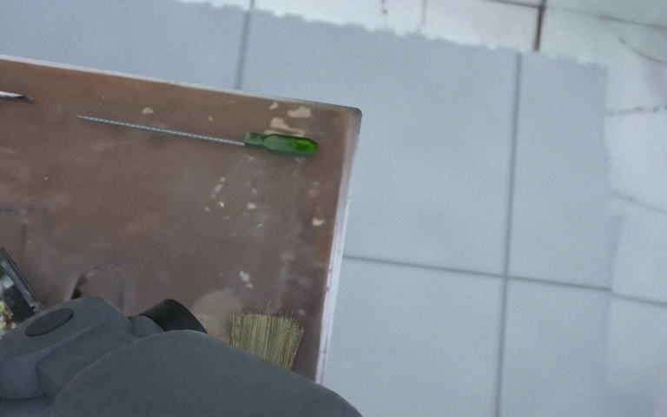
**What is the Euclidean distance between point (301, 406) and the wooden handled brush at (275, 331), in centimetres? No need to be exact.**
About 55 cm, straight-line.

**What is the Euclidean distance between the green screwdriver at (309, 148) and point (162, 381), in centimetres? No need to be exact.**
About 56 cm, straight-line.

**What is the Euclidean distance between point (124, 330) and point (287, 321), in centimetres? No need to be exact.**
About 40 cm, straight-line.

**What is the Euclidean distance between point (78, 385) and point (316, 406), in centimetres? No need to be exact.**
About 13 cm, straight-line.

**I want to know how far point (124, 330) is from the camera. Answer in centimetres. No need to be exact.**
Somewhere near 59 cm.

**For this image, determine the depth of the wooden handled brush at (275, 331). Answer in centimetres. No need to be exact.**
Maybe 98 cm.

